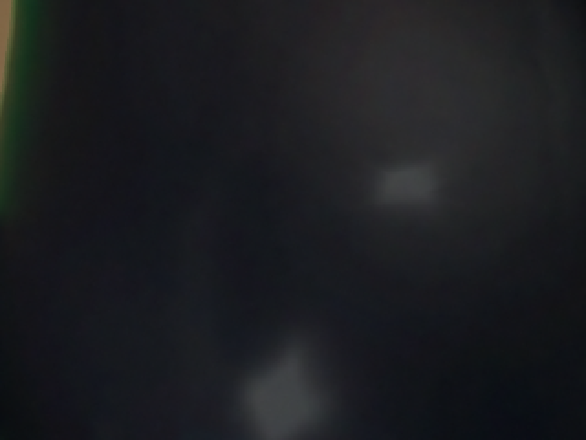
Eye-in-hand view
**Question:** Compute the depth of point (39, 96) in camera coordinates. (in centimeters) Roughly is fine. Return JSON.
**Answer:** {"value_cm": 9}

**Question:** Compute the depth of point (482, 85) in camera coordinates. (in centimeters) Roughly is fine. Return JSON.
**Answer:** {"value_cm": 7}

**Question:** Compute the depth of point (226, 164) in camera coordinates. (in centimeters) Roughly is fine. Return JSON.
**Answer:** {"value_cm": 8}

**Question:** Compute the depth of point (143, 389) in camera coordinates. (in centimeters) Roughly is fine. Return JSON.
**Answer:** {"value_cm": 8}

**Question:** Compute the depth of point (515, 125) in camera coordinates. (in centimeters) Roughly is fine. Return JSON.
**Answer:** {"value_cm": 7}

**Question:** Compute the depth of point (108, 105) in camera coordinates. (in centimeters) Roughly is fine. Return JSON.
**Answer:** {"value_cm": 8}

